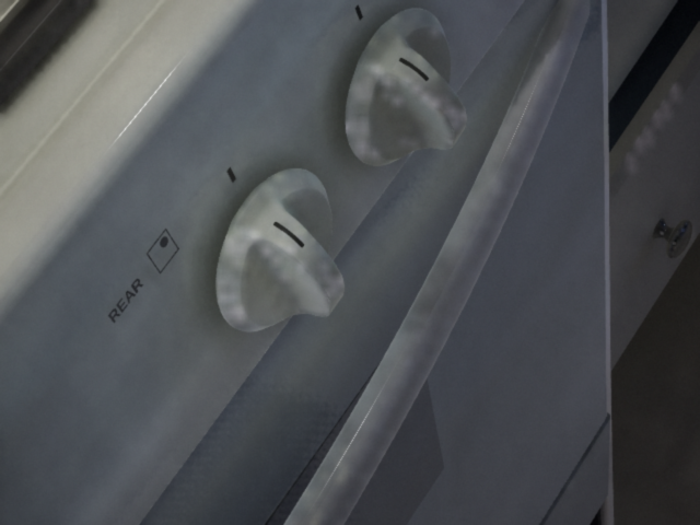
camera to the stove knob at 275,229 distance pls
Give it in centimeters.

52.6

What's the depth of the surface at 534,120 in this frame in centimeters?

66.9

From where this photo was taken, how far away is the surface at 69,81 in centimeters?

50.9

